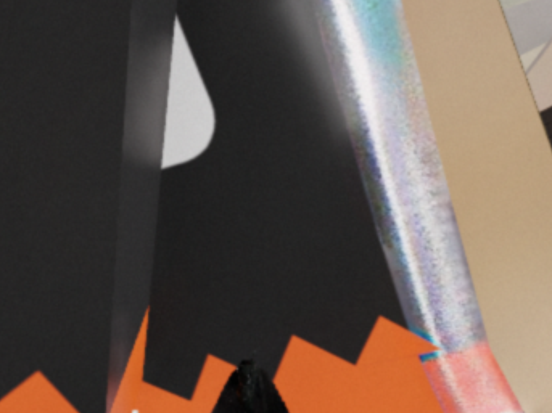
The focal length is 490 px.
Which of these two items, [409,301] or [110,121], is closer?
[110,121]

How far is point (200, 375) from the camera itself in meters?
0.133

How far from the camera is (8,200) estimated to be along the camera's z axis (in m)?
0.066

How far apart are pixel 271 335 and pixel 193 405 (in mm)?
33

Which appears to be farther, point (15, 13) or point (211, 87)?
point (211, 87)

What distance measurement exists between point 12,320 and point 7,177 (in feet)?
0.077

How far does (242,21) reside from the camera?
0.333 feet

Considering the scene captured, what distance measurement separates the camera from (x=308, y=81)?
0.106m

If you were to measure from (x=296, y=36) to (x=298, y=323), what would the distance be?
0.070 m

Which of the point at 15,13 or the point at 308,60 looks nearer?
the point at 15,13

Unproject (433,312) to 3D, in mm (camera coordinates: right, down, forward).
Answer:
(39, 27, 126)

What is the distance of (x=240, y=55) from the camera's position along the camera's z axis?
10.3 cm

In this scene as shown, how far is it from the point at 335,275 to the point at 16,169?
0.259ft

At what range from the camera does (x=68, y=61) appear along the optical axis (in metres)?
0.061

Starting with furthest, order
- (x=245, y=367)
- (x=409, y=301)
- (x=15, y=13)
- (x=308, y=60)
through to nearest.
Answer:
1. (x=409, y=301)
2. (x=308, y=60)
3. (x=245, y=367)
4. (x=15, y=13)

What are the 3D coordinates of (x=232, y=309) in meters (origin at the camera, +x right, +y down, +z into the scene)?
(-0.011, 0.026, 0.125)

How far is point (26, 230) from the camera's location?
0.068 meters

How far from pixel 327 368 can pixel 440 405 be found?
0.112 feet

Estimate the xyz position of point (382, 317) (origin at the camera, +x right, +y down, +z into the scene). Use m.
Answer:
(0.027, 0.028, 0.127)

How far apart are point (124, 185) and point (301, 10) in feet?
0.182

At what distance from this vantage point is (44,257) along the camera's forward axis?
6.9 centimetres

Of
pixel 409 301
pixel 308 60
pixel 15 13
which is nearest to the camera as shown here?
pixel 15 13

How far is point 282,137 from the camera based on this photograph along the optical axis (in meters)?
0.109
